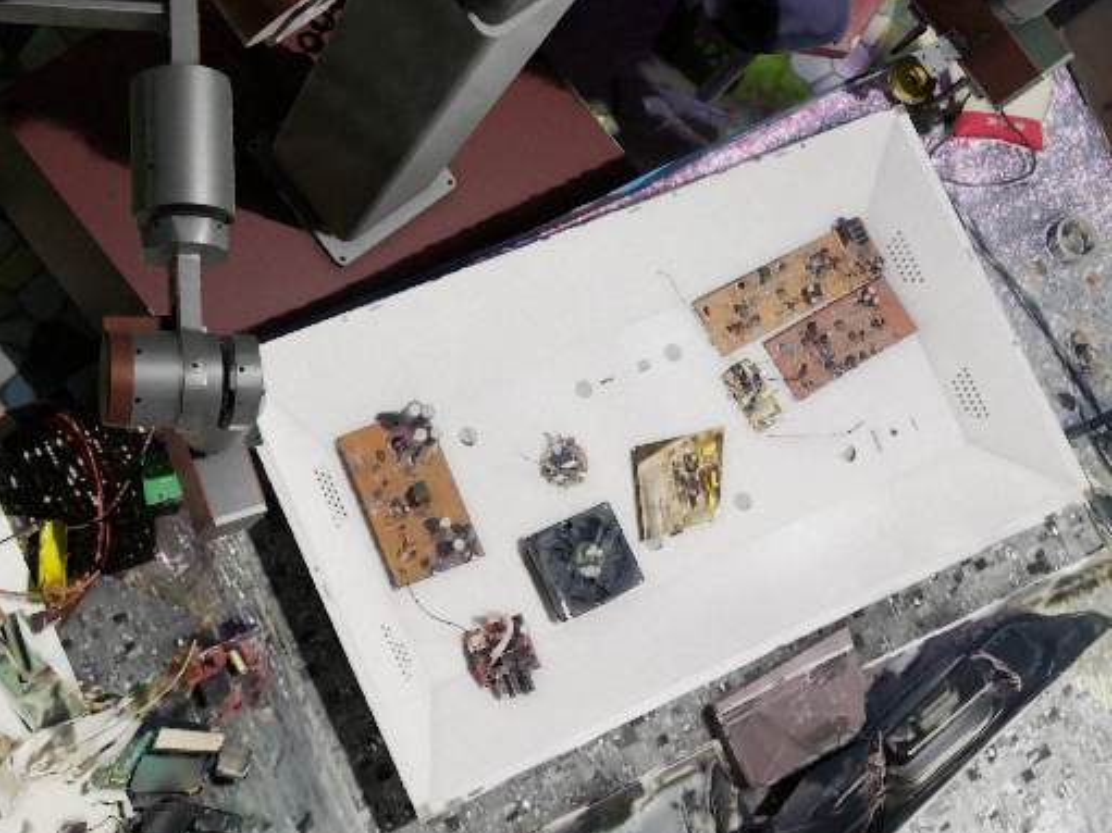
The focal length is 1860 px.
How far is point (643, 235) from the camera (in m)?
1.716
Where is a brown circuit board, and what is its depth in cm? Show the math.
Location: (403, 494)
Edges: (384, 420), (445, 571)
Apparent size = √((445 - 384)² + (571 - 420)²) = 163 px
Real size ≈ 14.3 cm
Depth = focal length · real size / apparent size = 1860 · 14.3 / 163 = 163.2 cm
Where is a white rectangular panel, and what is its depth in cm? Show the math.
Location: (843, 546)
Edges: (552, 235), (757, 658)
Apparent size = √((757 - 552)² + (658 - 235)²) = 470 px
Real size ≈ 41.9 cm
Depth = focal length · real size / apparent size = 1860 · 41.9 / 470 = 165.8 cm
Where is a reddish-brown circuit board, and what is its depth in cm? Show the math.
Location: (817, 344)
Edges: (821, 306), (857, 365)
Apparent size = √((857 - 821)² + (365 - 306)²) = 69 px
Real size ≈ 6.5 cm
Depth = focal length · real size / apparent size = 1860 · 6.5 / 69 = 175.2 cm
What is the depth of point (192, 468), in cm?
141.4
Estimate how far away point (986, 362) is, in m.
1.785
